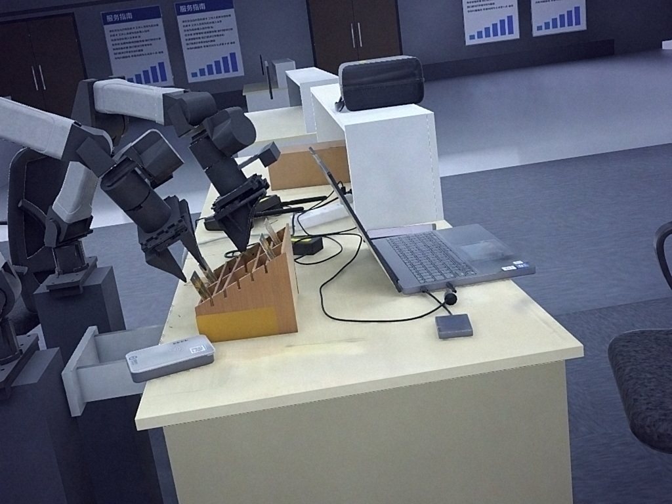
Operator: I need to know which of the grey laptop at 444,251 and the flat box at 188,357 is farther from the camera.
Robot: the grey laptop
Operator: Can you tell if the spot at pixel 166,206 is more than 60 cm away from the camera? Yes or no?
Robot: yes
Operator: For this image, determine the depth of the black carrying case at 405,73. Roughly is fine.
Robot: 198 cm
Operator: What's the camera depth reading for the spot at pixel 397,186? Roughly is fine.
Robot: 180 cm
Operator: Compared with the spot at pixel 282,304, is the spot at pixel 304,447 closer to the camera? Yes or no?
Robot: yes
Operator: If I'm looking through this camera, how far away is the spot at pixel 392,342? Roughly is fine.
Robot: 116 cm
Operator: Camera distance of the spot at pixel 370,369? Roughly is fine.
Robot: 107 cm
